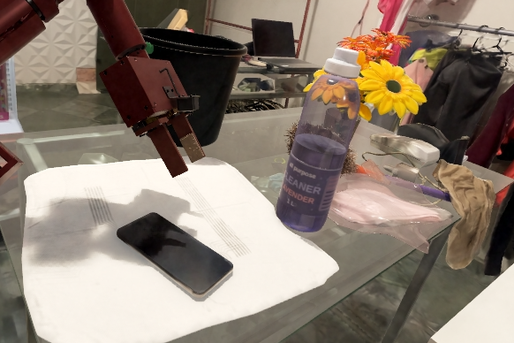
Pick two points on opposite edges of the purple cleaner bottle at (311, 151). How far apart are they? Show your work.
True size ≈ 7.4 cm
Endpoints: (292, 146), (344, 160)
Apparent size = sqrt((344 - 292)^2 + (160 - 146)^2) = 54 px
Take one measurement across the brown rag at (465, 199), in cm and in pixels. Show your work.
True size ≈ 17.8 cm
Endpoints: (460, 165), (475, 257)
Apparent size = sqrt((475 - 460)^2 + (257 - 165)^2) = 93 px
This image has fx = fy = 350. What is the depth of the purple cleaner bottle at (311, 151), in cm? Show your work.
Depth = focal length * true size / apparent size = 350 * 7.4 / 54 = 48.0 cm
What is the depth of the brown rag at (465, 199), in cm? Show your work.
Depth = focal length * true size / apparent size = 350 * 17.8 / 93 = 67.0 cm
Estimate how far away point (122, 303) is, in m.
0.370
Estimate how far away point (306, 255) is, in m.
0.491
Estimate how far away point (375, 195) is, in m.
0.630
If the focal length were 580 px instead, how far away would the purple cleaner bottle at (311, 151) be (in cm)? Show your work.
Depth = focal length * true size / apparent size = 580 * 7.4 / 54 = 79.5 cm
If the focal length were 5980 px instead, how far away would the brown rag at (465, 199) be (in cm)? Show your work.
Depth = focal length * true size / apparent size = 5980 * 17.8 / 93 = 1144.6 cm
